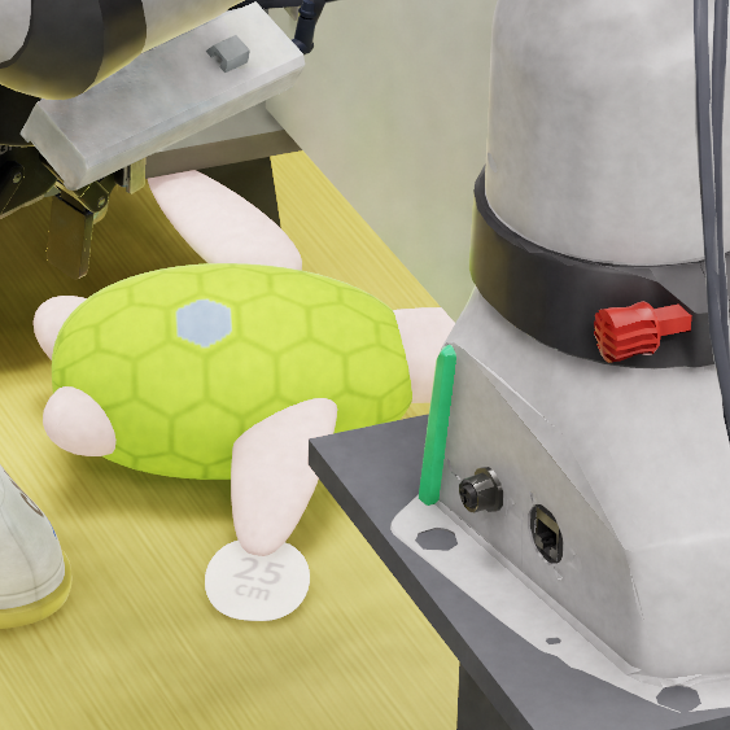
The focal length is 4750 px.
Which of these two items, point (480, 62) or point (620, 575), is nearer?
point (620, 575)

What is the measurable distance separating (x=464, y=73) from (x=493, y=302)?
1.347ft

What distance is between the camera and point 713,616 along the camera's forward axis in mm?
1731

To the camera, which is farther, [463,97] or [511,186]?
[463,97]

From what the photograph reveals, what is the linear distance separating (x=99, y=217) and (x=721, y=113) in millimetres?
627

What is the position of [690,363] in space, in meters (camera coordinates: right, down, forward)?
(0.119, 0.000, 1.741)

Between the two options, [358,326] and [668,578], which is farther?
[358,326]

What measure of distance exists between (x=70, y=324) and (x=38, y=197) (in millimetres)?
180

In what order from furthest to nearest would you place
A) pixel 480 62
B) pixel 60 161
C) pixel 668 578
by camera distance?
pixel 480 62, pixel 60 161, pixel 668 578

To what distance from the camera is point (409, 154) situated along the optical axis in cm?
224.8

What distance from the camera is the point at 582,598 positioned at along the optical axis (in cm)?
176.0

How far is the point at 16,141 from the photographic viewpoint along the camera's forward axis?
2.07m

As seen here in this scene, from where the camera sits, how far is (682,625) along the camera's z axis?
1.73 meters

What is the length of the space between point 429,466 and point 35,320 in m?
0.57

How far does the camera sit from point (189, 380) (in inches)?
89.54

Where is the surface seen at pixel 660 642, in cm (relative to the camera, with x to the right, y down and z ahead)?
(10.8, 10.1, 173.3)

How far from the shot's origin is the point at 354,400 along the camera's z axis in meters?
2.29

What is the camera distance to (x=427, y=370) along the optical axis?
91.20 inches

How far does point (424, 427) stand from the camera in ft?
6.19

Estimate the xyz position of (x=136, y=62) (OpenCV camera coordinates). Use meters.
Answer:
(-0.098, -0.129, 2.034)

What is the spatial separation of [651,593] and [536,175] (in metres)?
0.16

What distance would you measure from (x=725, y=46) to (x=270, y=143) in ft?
2.64

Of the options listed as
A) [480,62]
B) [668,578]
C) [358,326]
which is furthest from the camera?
[358,326]
